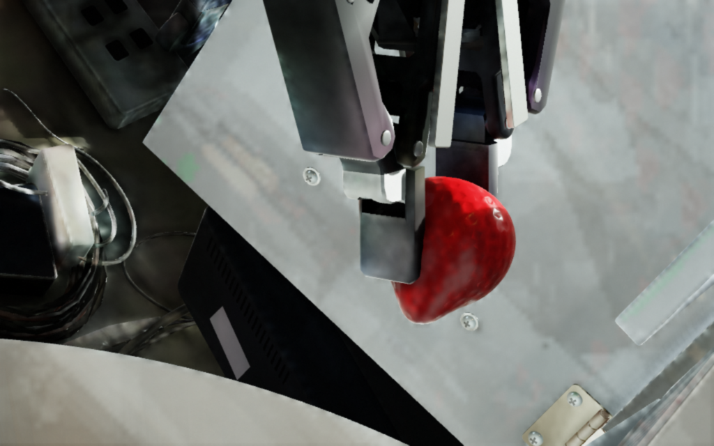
**Question:** Please report the distance between the lens and the white power supply at x=67, y=193. Use cm. Number only.
**Answer:** 191

**Question:** The red fruit at x=484, y=242 is how far from the white power supply at x=67, y=193? Use cm. Number only.
**Answer:** 138

**Question:** pixel x=215, y=139 or the red fruit at x=484, y=242 nearer to camera
**Answer:** red fruit at x=484, y=242

**Question:** I'd like the distance from the camera to pixel x=269, y=195. Use cm. Number only.
**Answer:** 84

**Question:** the depth at pixel x=146, y=329? Use cm. Number only.
**Answer:** 190

**Question:** Depth estimate for pixel x=111, y=108, please. Use cm. Number only.
**Answer:** 207

**Question:** Check whether the distance from the camera to pixel x=137, y=74 is below 510 centimetres.
**Answer:** Yes.

**Question:** Determine whether pixel x=259, y=263 is positioned at a distance of less than 200 centimetres from the camera.
**Answer:** Yes.

